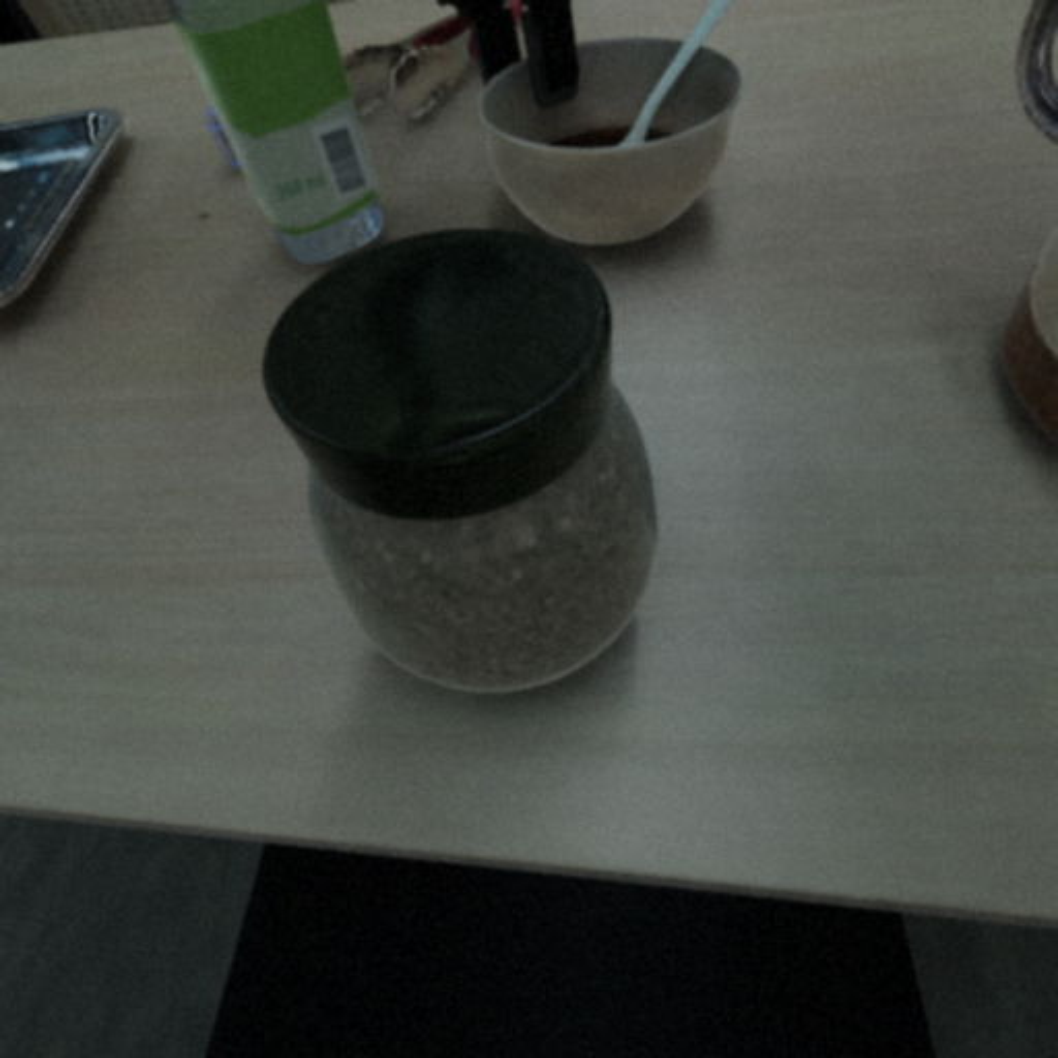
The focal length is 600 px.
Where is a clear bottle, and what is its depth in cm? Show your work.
Position in the image: (310, 129)
Edge pixels: (227, 140), (349, 83)
Size in pixels = √((349 - 227)² + (140 - 83)²) = 135 px
Physical size ≈ 6.2 cm
Depth = focal length · physical size / size in pixels = 600 · 6.2 / 135 = 27.6 cm
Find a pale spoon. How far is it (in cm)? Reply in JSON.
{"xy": [693, 46], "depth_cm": 28.3}
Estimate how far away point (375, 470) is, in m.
0.097
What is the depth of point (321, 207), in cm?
29.4
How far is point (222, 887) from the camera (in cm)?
80.9
